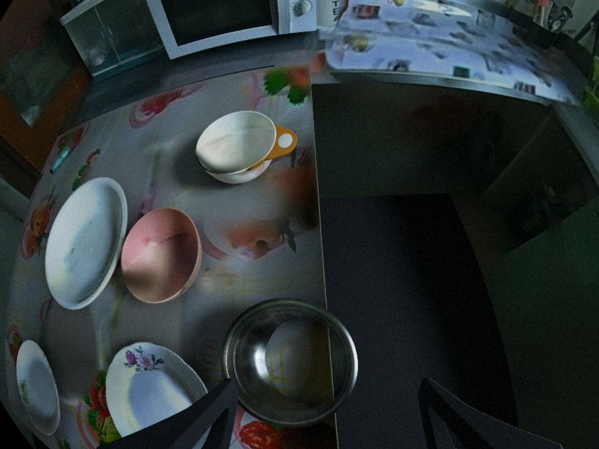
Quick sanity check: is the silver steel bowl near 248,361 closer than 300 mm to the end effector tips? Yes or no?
Yes.
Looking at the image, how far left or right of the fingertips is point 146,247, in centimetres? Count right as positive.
-22.2
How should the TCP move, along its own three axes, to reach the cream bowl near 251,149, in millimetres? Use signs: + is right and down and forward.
(-106, -116, 282)
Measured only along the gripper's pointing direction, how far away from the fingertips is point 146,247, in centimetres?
16.7
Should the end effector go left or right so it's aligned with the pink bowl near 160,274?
left
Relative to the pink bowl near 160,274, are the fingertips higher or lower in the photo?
Lower.
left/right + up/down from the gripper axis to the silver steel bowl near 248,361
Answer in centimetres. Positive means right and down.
(-7.8, 8.8)
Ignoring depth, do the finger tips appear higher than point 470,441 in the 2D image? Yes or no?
Yes.
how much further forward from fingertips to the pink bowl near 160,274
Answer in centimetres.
16.2
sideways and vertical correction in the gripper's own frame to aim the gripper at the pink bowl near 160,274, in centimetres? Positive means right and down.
(-20.2, 2.6)
